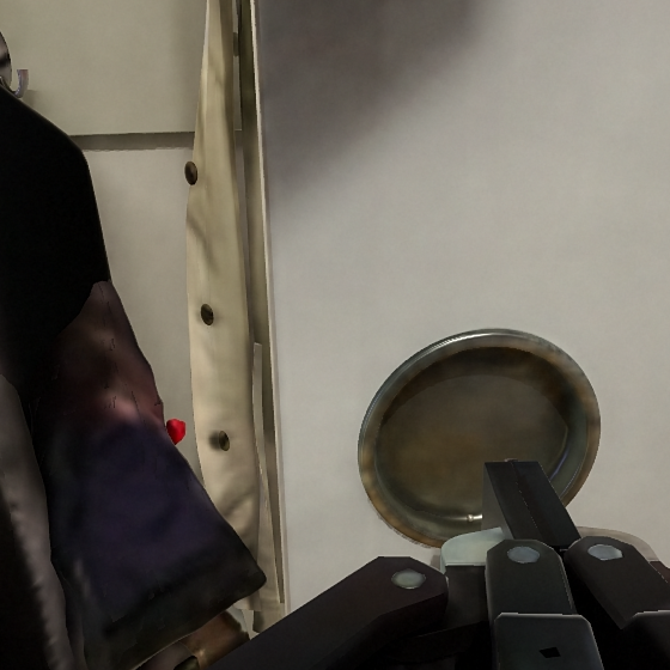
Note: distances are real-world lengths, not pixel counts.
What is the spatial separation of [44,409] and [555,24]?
19.21 inches

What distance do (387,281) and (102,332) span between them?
48.5 centimetres

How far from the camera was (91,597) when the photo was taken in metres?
0.516

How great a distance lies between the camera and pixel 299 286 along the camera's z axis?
0.598 feet

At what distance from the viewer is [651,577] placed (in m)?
0.114

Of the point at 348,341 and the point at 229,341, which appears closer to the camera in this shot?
the point at 348,341

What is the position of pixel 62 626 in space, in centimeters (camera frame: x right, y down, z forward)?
(-17.6, 18.8, 52.0)

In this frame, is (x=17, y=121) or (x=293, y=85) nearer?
(x=293, y=85)

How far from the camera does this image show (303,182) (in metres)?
0.174

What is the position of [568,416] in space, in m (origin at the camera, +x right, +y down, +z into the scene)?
(0.061, 0.021, 0.209)

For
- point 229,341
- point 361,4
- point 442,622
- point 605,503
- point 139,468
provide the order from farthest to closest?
1. point 229,341
2. point 139,468
3. point 605,503
4. point 361,4
5. point 442,622

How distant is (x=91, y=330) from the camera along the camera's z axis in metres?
0.623

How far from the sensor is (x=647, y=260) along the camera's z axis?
0.189 m

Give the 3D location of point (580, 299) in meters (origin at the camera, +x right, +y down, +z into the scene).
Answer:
(0.058, -0.008, 0.191)

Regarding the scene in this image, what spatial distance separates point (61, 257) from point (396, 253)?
0.486 m

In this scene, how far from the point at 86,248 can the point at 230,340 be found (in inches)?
5.28

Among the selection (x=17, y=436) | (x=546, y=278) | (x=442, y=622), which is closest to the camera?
(x=442, y=622)

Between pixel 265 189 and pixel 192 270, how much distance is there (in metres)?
0.470

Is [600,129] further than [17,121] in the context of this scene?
No

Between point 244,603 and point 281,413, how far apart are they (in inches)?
21.22

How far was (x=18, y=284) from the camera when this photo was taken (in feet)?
1.901

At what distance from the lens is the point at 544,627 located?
0.317 ft

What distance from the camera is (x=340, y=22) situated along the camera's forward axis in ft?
0.537
